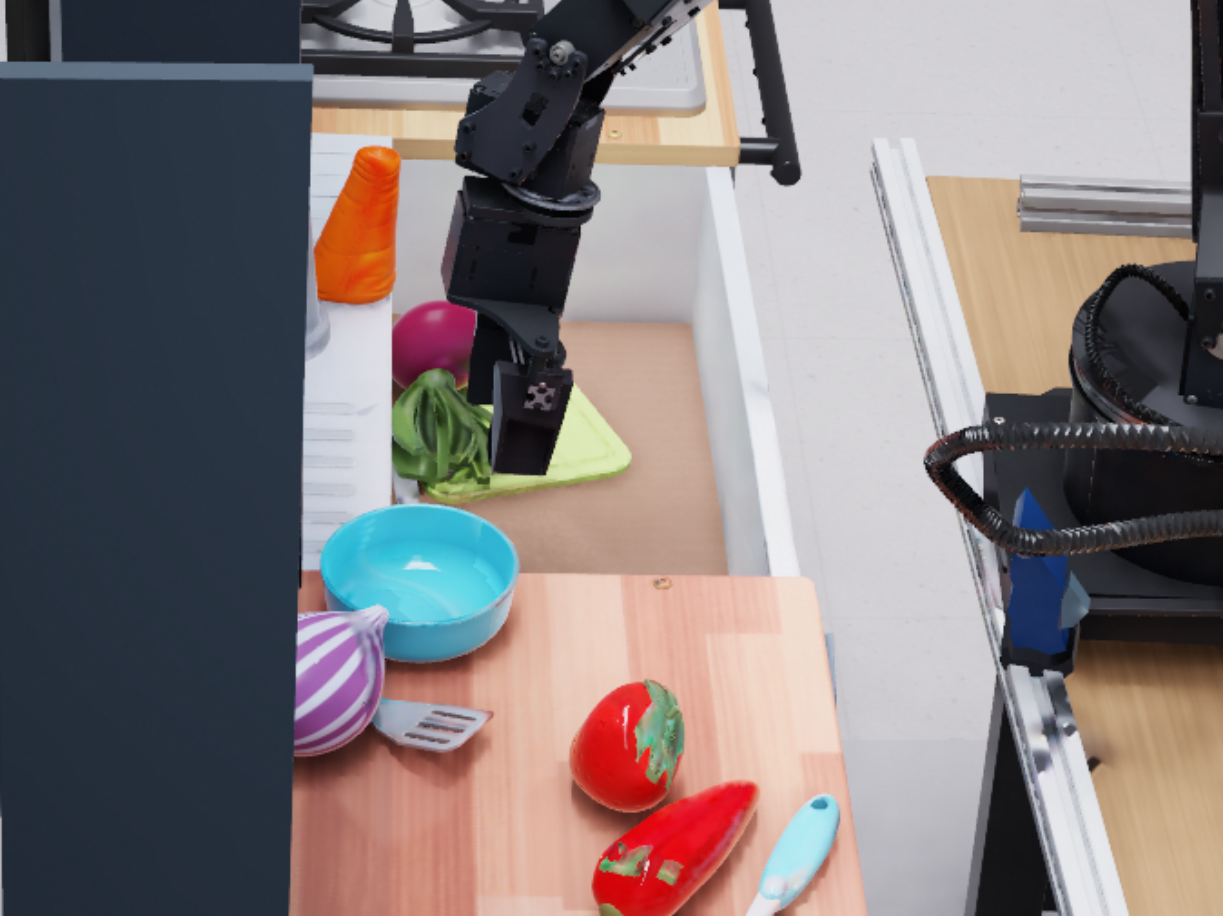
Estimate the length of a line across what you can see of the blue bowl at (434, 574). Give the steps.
Physical size ≈ 7.1 cm
Opposite edges: (322, 583), (517, 583)
Size in the image = 517 - 322 = 195 px
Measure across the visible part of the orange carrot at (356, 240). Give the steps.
Physical size ≈ 6.8 cm
Opposite edges: (354, 304), (359, 149)
Size in the image = sqrt((359 - 354)^2 + (304 - 149)^2) = 155 px
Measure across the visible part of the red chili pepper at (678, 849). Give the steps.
Physical size ≈ 2.9 cm
Opposite edges: (646, 818), (707, 878)
Size in the image = sqrt((707 - 646)^2 + (878 - 818)^2) = 86 px
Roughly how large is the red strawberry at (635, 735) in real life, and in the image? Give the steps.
Physical size ≈ 4.6 cm
Opposite edges: (602, 803), (660, 685)
Size in the image = sqrt((660 - 602)^2 + (803 - 685)^2) = 131 px
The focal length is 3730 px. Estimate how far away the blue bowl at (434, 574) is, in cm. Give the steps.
Distance = focal length * physical size / size in the image = 3730 * 7.1 / 195 = 135.8 cm
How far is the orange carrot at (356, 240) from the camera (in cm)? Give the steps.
Distance = focal length * physical size / size in the image = 3730 * 6.8 / 155 = 163.6 cm
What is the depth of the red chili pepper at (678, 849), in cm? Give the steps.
Distance = focal length * physical size / size in the image = 3730 * 2.9 / 86 = 125.8 cm
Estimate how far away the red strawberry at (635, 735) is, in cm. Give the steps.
Distance = focal length * physical size / size in the image = 3730 * 4.6 / 131 = 131.0 cm
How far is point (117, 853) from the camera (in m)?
1.049
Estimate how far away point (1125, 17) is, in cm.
297.5
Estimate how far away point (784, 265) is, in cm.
261.3
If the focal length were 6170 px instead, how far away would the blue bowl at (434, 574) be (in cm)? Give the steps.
Distance = focal length * physical size / size in the image = 6170 * 7.1 / 195 = 224.7 cm
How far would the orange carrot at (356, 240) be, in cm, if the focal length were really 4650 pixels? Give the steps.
Distance = focal length * physical size / size in the image = 4650 * 6.8 / 155 = 204.0 cm
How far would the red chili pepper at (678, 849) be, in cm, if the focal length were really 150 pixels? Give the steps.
Distance = focal length * physical size / size in the image = 150 * 2.9 / 86 = 5.1 cm
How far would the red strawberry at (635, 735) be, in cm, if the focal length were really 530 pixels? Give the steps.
Distance = focal length * physical size / size in the image = 530 * 4.6 / 131 = 18.6 cm
